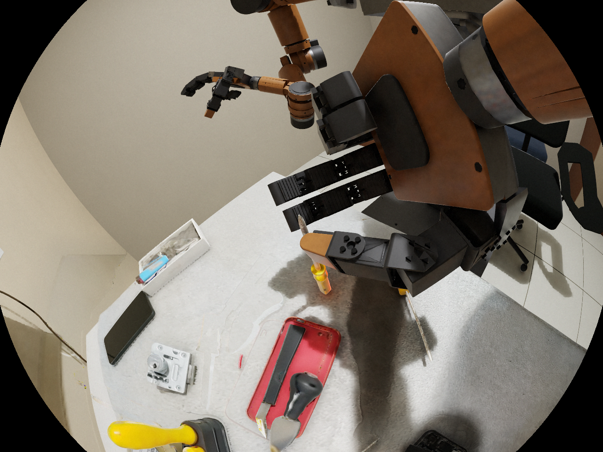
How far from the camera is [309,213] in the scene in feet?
0.701

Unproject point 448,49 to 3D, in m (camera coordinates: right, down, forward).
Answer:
(0.075, -0.089, 0.064)

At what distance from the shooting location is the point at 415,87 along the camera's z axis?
9.4 centimetres

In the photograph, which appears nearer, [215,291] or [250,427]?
[250,427]

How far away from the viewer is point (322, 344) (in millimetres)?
221

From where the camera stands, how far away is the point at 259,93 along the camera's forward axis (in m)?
1.395

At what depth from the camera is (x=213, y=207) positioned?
1594 millimetres

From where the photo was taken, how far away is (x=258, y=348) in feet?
0.773

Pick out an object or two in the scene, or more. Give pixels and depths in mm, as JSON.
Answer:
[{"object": "silver door lock", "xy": [167, 364], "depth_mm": 214}, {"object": "big yellow screwdriver", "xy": [183, 433], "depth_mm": 121}, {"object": "slim knife", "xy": [281, 368], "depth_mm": 202}]

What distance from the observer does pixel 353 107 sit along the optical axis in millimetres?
132

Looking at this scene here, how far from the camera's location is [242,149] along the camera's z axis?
1542 mm

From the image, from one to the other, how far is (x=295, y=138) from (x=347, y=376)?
187.5 cm

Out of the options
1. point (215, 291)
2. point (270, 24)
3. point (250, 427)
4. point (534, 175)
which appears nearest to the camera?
point (250, 427)

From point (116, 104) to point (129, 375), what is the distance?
139.2cm

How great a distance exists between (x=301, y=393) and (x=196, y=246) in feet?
0.989

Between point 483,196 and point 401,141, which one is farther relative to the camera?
point 401,141

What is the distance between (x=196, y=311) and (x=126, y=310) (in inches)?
7.49

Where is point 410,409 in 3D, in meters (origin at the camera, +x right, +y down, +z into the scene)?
(0.112, 0.189, 0.143)
